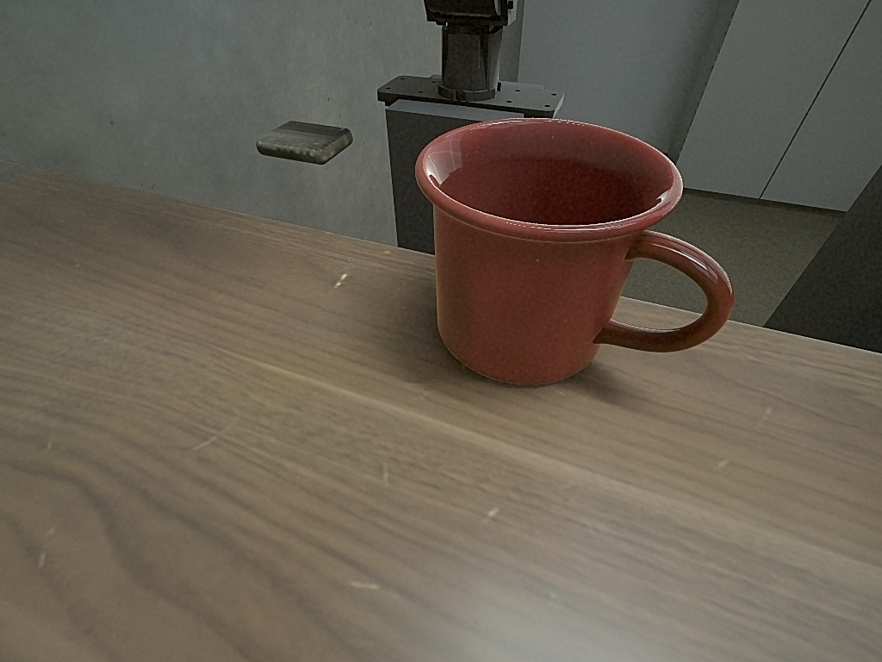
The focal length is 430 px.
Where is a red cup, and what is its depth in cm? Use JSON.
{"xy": [545, 270], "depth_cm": 13.9}
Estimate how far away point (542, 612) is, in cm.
12.6
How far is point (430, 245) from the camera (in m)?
0.546
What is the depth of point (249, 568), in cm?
13.4
